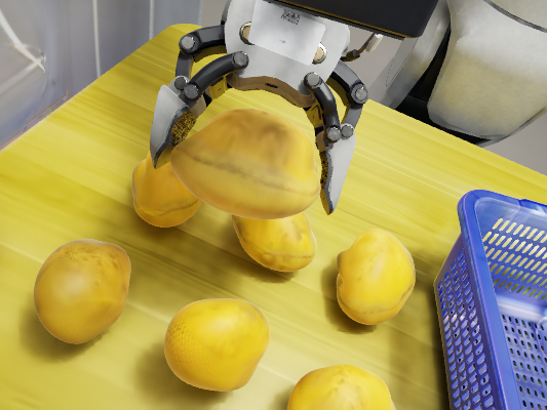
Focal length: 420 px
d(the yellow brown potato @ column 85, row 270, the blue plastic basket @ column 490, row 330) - 26.9 cm
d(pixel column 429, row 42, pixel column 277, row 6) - 47.4 cm
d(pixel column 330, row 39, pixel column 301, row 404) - 23.4 cm
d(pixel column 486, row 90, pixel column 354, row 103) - 43.6 cm
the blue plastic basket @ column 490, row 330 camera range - 27.6 cm
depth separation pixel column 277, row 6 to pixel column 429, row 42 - 39.1 cm
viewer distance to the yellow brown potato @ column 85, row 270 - 27.8 cm
